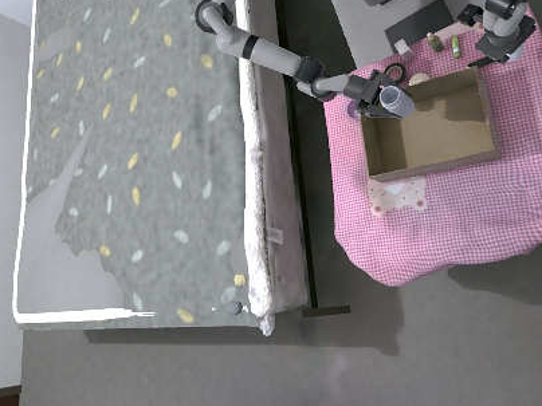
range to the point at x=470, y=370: 1.57 m
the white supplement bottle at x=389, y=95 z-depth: 1.12 m
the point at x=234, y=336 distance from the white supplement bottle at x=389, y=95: 1.32 m
